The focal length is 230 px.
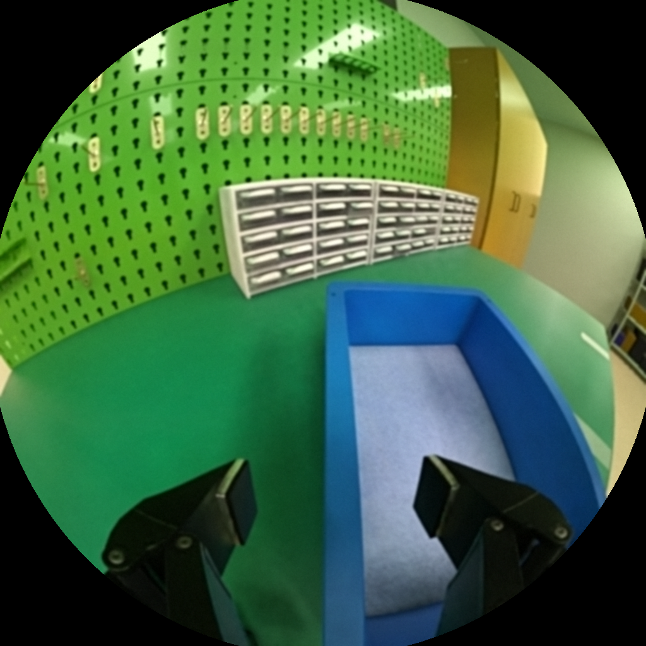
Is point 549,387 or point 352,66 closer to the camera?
point 549,387

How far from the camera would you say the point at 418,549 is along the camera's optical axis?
118 mm

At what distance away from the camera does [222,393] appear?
26.8 cm

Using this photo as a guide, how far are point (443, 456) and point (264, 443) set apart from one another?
0.633 ft

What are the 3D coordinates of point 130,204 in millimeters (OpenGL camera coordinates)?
(-413, 255, -322)

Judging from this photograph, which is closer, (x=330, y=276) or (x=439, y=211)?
(x=330, y=276)

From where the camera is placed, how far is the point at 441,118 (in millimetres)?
597

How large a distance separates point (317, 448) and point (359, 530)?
137 mm

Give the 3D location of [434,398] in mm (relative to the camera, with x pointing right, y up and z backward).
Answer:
(139, -94, -254)

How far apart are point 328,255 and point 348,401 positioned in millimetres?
416

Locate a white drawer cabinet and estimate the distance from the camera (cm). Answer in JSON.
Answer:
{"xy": [289, 211], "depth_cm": 39.5}

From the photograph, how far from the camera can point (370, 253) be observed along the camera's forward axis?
57.9 cm

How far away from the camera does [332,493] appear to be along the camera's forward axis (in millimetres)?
102

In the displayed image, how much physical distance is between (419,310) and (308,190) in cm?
30.4

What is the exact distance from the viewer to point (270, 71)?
297 millimetres

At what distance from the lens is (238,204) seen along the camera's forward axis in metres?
0.341

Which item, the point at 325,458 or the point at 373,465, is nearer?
the point at 325,458

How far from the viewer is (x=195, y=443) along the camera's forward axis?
0.684 feet
